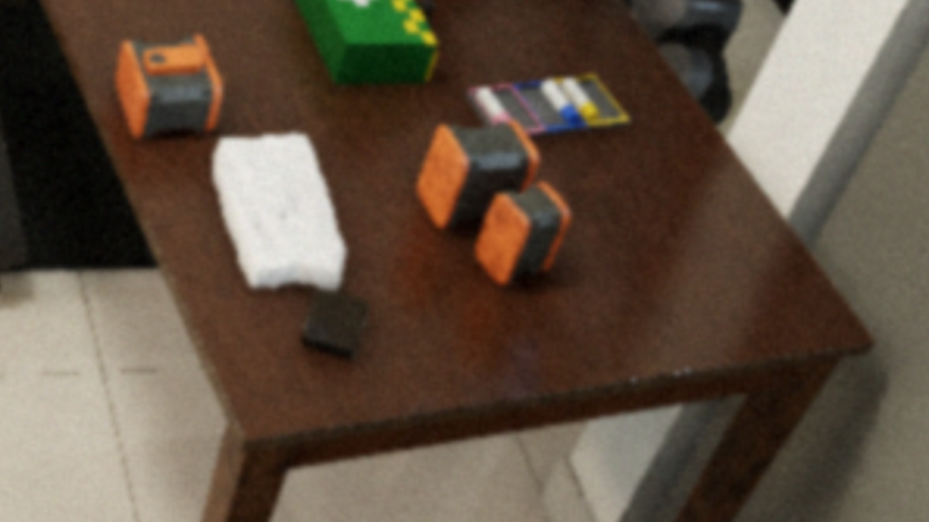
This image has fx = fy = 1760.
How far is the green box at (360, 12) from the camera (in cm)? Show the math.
Physical size ≈ 15.1 cm
Opposite edges: (301, 12), (434, 12)
Size in the image = 434 - 301 = 133 px
Distance = focal length × physical size / size in the image = 1760 × 15.1 / 133 = 199.8 cm
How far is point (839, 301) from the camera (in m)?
1.896
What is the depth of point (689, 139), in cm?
203.4
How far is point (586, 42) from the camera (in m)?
2.118
